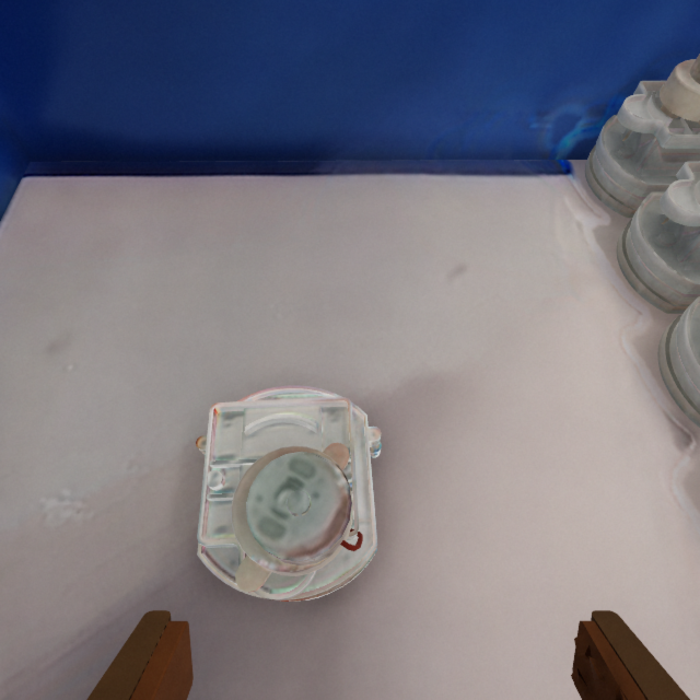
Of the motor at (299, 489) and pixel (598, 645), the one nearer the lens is pixel (598, 645).
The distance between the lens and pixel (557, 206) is 26.4 centimetres.
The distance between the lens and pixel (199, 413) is 20.0 centimetres.
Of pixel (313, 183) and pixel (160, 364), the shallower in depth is pixel (160, 364).
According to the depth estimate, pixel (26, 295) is 23.1 centimetres from the camera.
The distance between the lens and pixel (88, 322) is 22.4 centimetres.
